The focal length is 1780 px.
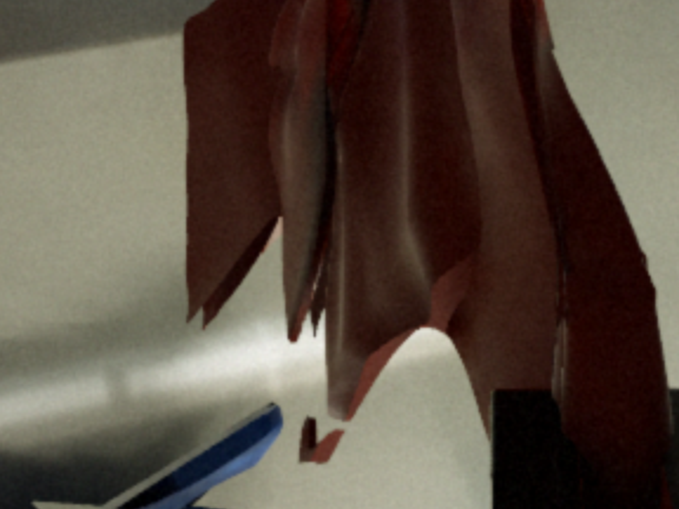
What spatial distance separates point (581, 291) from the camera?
15.7 cm

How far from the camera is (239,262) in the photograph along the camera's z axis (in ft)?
1.057

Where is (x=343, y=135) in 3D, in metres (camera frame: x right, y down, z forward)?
(0.001, -0.017, 0.251)

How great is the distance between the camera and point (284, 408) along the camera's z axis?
51.8 cm

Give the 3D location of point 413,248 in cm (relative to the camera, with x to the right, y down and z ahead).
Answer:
(0.9, -0.1, 21.8)

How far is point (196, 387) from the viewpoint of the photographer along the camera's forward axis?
1.651 ft

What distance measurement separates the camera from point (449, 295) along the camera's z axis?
21.5 cm

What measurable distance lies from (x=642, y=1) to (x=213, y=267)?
0.608ft

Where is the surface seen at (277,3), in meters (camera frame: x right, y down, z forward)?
(-0.011, -0.045, 0.319)

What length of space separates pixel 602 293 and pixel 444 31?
0.219 ft

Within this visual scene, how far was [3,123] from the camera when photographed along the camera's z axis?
0.433 metres

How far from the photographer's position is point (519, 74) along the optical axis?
0.153 meters

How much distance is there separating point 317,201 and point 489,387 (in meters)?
0.064

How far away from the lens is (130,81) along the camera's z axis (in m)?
0.435

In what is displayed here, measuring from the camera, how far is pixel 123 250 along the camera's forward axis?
0.466 meters
